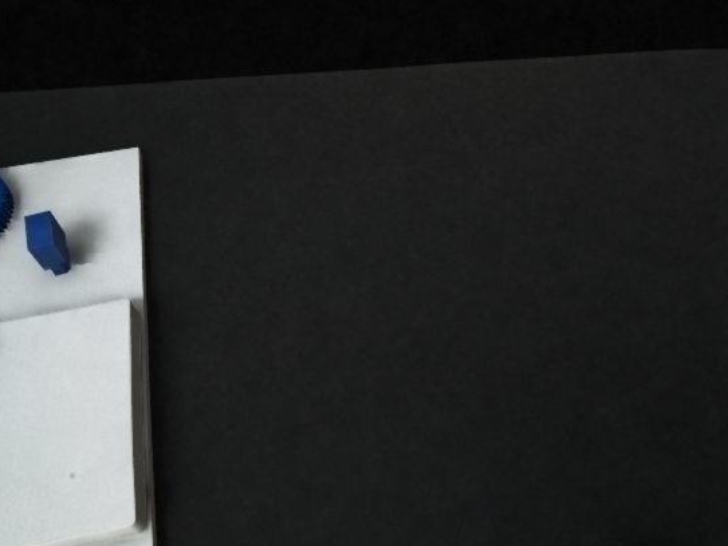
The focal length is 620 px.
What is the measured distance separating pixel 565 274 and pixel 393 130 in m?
0.13

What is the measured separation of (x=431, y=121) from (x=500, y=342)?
15.1 cm

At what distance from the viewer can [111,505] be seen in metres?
0.24

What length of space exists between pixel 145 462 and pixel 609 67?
0.35 meters

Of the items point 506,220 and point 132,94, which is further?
point 132,94

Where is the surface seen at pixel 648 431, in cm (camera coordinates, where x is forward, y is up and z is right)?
(27.0, -7.1, 12.6)

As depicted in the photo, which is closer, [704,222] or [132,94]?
[704,222]

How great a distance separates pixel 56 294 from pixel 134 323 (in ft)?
0.17

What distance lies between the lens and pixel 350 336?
0.986 feet

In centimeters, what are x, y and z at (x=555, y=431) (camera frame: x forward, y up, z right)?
(27.1, -7.1, 8.5)

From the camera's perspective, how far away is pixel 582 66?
405mm

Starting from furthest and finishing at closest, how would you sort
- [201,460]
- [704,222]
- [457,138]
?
[457,138], [704,222], [201,460]

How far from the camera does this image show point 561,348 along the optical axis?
0.965 feet

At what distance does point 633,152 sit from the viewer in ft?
1.19

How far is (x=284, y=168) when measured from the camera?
36.2cm

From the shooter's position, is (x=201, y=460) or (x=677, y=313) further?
(x=677, y=313)

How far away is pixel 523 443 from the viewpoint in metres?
0.27

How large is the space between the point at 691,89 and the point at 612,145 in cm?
7.3

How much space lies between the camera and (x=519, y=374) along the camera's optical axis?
287 millimetres

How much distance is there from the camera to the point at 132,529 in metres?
0.24

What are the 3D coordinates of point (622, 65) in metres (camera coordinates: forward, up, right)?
(0.405, 0.130, 0.164)

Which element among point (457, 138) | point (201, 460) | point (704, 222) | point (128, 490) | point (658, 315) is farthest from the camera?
point (457, 138)

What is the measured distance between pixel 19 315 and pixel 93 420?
81 mm
